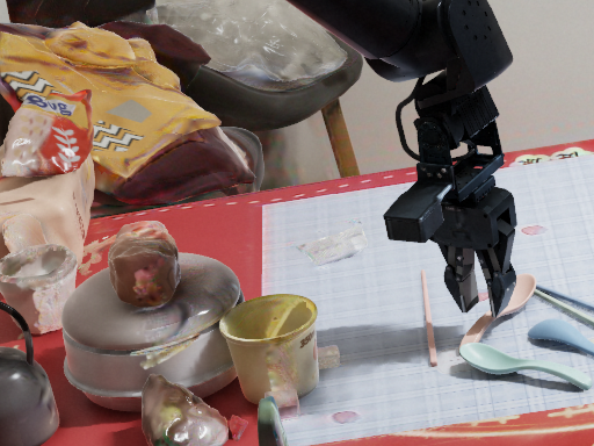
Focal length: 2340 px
How far is the snack packet @ 51,139 from where the picture was taken?
1. 2.9 meters
2. 12.4 meters
3. 6.0 meters
4. 25.8 meters

1

From the camera, how far is the mug @ 272,346?
1. 2.4 meters
2. 1.5 meters

1

What's the camera depth reading for the large round lidded container @ 98,318?
1. 4.0 meters
2. 2.5 meters
3. 6.7 meters
4. 1.5 meters

2

Would you say the green spoon @ 506,362 lies more than 3.7 meters from where the camera is?
1. No
2. Yes

1

